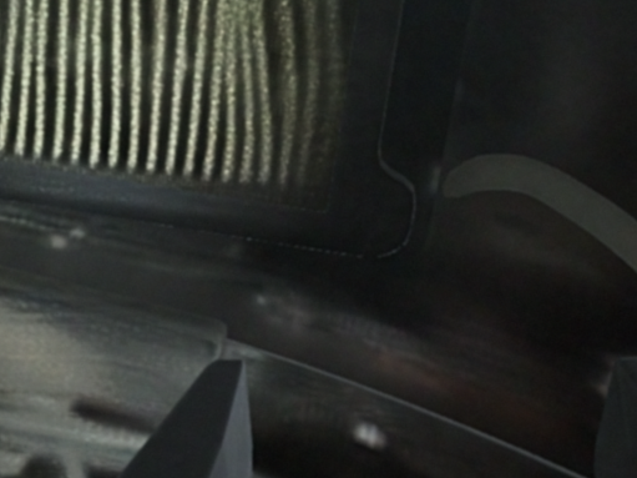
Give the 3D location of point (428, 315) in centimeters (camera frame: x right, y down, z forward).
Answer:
(3.0, 2.1, 27.7)

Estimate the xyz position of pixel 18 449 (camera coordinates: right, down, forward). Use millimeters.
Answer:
(-65, 46, 223)

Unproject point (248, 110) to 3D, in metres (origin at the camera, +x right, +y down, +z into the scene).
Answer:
(-0.016, -0.030, 0.248)

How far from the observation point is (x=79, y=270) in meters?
0.285

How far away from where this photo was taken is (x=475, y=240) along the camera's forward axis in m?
0.272

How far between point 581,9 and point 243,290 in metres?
0.117

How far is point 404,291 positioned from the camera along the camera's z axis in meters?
0.281

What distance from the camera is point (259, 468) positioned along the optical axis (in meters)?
0.226

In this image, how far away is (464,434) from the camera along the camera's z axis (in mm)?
212

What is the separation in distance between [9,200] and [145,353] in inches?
2.66

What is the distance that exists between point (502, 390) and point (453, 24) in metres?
0.092

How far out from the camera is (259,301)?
290 millimetres

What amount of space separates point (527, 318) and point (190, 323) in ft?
0.300

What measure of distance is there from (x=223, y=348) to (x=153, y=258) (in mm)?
63

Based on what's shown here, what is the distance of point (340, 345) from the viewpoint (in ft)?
0.929

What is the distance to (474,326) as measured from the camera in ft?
0.886

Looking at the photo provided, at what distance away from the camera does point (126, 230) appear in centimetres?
29.1
